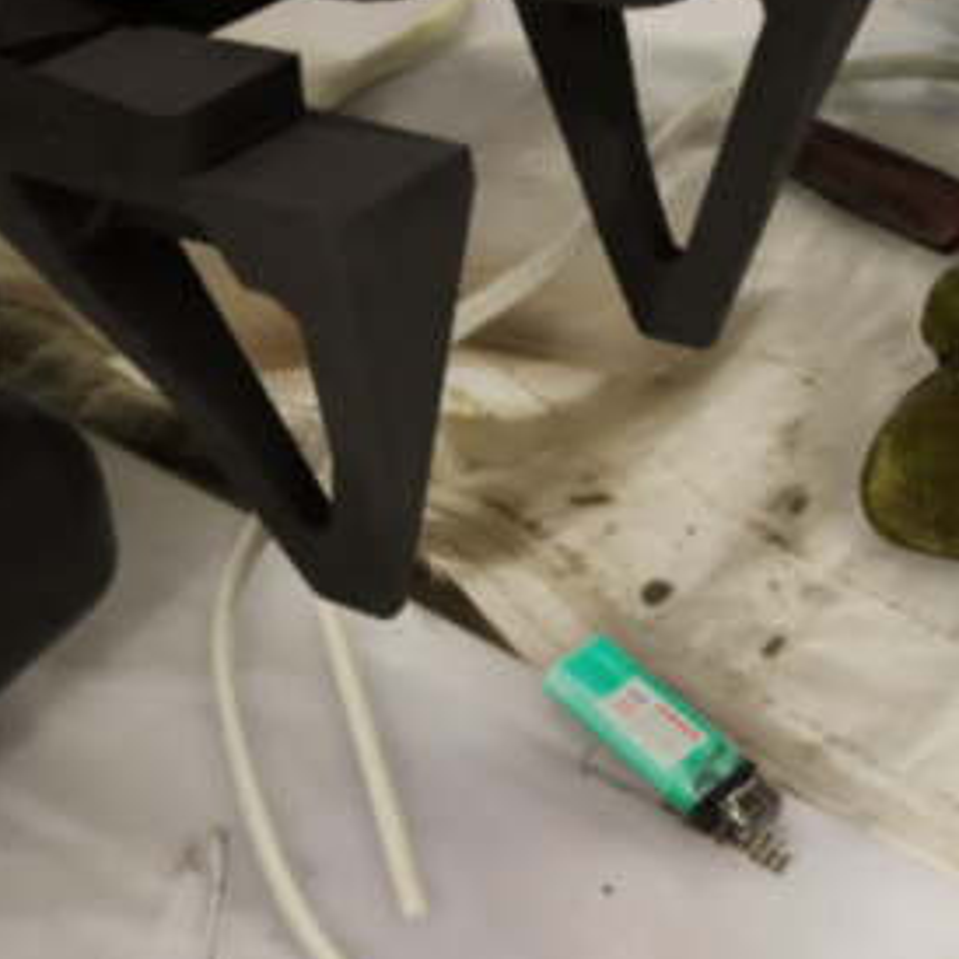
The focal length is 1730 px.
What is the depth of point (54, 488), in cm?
43.1
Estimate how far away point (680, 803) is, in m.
0.50
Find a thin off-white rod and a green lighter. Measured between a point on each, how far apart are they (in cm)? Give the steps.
Thin off-white rod: at (407, 869), depth ~ 47.4 cm
Green lighter: at (656, 750), depth ~ 50.1 cm
Difference across the image ~ 7.5 cm
Depth difference = 50.1 - 47.4 = 2.7 cm
Total distance = sqrt(difference across the image**2 + depth difference**2) = sqrt(7.5**2 + 2.7**2) = 8.0 cm
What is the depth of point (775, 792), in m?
0.50
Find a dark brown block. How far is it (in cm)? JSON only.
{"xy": [869, 194], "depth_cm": 66.9}
